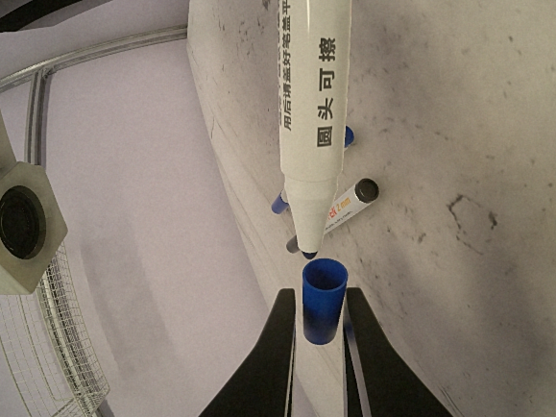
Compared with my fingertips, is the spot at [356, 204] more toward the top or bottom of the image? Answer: The spot at [356, 204] is closer to the top edge than the fingertips.
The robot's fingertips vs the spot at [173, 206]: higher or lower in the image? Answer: The robot's fingertips are lower in the image.
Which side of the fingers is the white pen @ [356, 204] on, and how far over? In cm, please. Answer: My estimate is 1.8 cm to the right.
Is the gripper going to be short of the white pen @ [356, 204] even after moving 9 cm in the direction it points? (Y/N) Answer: N
